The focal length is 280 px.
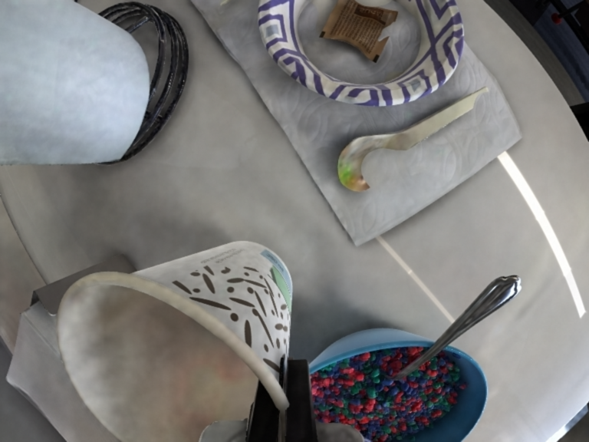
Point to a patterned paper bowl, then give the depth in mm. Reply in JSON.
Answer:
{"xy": [444, 24], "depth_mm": 146}

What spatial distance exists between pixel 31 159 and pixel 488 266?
1.126ft

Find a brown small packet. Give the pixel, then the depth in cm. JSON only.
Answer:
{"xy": [366, 26], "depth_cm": 17.2}

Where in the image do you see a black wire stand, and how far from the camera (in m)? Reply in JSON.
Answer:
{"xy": [154, 116], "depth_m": 0.192}

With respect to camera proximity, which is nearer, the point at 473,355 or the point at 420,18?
the point at 420,18

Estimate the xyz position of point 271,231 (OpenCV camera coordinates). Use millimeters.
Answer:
(-18, 8, 215)

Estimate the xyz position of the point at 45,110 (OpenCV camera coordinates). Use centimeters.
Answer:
(-13.0, -5.7, 9.4)

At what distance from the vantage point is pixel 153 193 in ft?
0.730

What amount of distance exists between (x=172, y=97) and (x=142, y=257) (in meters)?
0.150

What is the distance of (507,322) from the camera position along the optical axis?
0.663ft

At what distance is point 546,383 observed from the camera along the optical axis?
205mm

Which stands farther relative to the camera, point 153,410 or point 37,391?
point 37,391

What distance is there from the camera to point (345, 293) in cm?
21.6

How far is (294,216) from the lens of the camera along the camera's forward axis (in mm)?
211

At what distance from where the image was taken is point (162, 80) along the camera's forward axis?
206mm

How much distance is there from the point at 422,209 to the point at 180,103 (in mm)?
217

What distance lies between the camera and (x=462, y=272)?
7.92 inches

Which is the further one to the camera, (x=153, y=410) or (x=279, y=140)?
(x=279, y=140)

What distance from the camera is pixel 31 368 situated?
130 millimetres

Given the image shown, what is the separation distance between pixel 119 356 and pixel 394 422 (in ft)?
0.758
